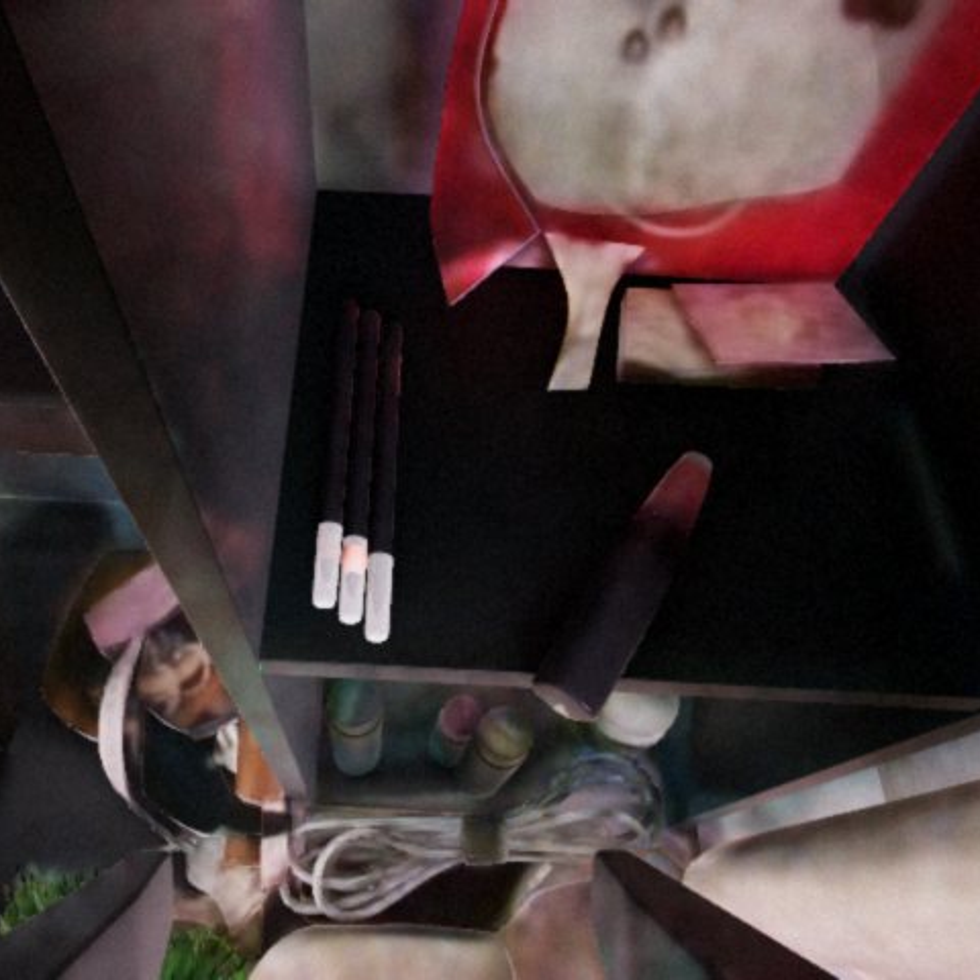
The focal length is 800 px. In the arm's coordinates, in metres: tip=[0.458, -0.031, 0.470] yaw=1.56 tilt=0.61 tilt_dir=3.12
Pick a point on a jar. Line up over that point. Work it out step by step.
Jar: pixel (476, 768)
Spot straight below the gripper: (367, 927)
Error right in the image ~ 0.066 m
Error up in the image ~ 0.085 m
Image right, in the arm's axes = (cos(yaw), sin(yaw)) = (cos(1.56), sin(1.56)) = (0.011, 1.000)
Image up, in the arm's axes = (-sin(yaw), cos(yaw)) = (-1.000, 0.011)
Move = error right * image right + error up * image up = 0.066 * (0.011, 1.000) + 0.085 * (-1.000, 0.011) = (-0.084, 0.067) m
New position = tip + move = (0.458, -0.031) + (-0.084, 0.067) = (0.374, 0.036) m
Length of the move = sqrt((-0.084)**2 + 0.067**2) = 0.107 m
Lined up already (within 0.02 m)? 0.107 >= 0.02, so no
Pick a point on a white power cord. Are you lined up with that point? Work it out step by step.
White power cord: pixel (468, 836)
Spot straight below the gripper: (367, 927)
Error right in the image ~ 0.062 m
Error up in the image ~ 0.050 m
Image right, in the arm's axes = (cos(yaw), sin(yaw)) = (cos(1.56), sin(1.56)) = (0.011, 1.000)
Image up, in the arm's axes = (-sin(yaw), cos(yaw)) = (-1.000, 0.011)
Move = error right * image right + error up * image up = 0.062 * (0.011, 1.000) + 0.050 * (-1.000, 0.011) = (-0.049, 0.063) m
New position = tip + move = (0.458, -0.031) + (-0.049, 0.063) = (0.409, 0.032) m
Length of the move = sqrt((-0.049)**2 + 0.063**2) = 0.080 m
Lined up (within 0.02 m)? 0.080 >= 0.02, so no
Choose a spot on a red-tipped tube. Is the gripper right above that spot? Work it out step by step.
Red-tipped tube: pixel (605, 619)
Spot straight below the gripper: (367, 927)
Error right in the image ~ 0.074 m
Error up in the image ~ 0.083 m
Image right, in the arm's axes = (cos(yaw), sin(yaw)) = (cos(1.56), sin(1.56)) = (0.011, 1.000)
Image up, in the arm's axes = (-sin(yaw), cos(yaw)) = (-1.000, 0.011)
Move = error right * image right + error up * image up = 0.074 * (0.011, 1.000) + 0.083 * (-1.000, 0.011) = (-0.082, 0.075) m
New position = tip + move = (0.458, -0.031) + (-0.082, 0.075) = (0.376, 0.044) m
Length of the move = sqrt((-0.082)**2 + 0.075**2) = 0.111 m
Lined up (within 0.02 m)? 0.111 >= 0.02, so no
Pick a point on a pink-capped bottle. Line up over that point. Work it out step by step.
Pink-capped bottle: pixel (444, 740)
Spot straight below the gripper: (367, 927)
Error right in the image ~ 0.049 m
Error up in the image ~ 0.106 m
Image right, in the arm's axes = (cos(yaw), sin(yaw)) = (cos(1.56), sin(1.56)) = (0.011, 1.000)
Image up, in the arm's axes = (-sin(yaw), cos(yaw)) = (-1.000, 0.011)
Move = error right * image right + error up * image up = 0.049 * (0.011, 1.000) + 0.106 * (-1.000, 0.011) = (-0.105, 0.050) m
New position = tip + move = (0.458, -0.031) + (-0.105, 0.050) = (0.353, 0.019) m
Length of the move = sqrt((-0.105)**2 + 0.050**2) = 0.116 m
Lined up already (within 0.02 m)? 0.116 >= 0.02, so no
